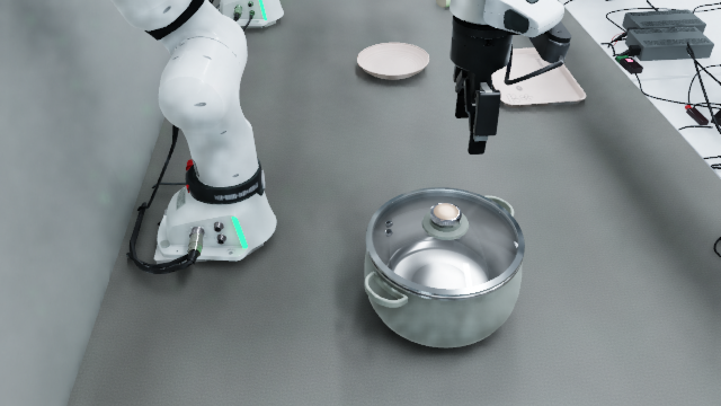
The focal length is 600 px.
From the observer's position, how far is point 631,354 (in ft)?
3.049

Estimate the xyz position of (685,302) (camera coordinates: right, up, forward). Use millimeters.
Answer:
(547, -168, 1005)

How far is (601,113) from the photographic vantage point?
4.829 ft

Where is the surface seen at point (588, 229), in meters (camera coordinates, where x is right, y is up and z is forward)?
(0.440, -0.051, 1.151)

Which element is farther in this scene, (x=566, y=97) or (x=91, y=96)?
(x=566, y=97)

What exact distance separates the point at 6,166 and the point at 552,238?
910 mm

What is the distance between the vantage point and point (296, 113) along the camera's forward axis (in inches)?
59.66

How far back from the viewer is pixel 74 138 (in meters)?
1.016

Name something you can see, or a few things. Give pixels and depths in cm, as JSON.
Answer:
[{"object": "electronic equipment", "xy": [671, 29], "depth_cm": 173.7}, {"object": "light green pot", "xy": [486, 317], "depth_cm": 88.4}, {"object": "pink plate", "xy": [377, 64], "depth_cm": 169.2}, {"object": "clear glass pot lid", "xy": [436, 238], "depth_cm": 89.8}]

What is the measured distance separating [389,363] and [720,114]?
106.6cm

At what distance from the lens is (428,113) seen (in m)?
1.496

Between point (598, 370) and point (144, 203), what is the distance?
0.916 metres

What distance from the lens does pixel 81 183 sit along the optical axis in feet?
3.376

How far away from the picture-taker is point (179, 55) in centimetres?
87.0

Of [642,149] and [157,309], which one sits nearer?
[157,309]

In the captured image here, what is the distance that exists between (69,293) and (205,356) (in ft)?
0.783

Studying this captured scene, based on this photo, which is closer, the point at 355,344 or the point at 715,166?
the point at 355,344

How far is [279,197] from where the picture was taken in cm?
125.4
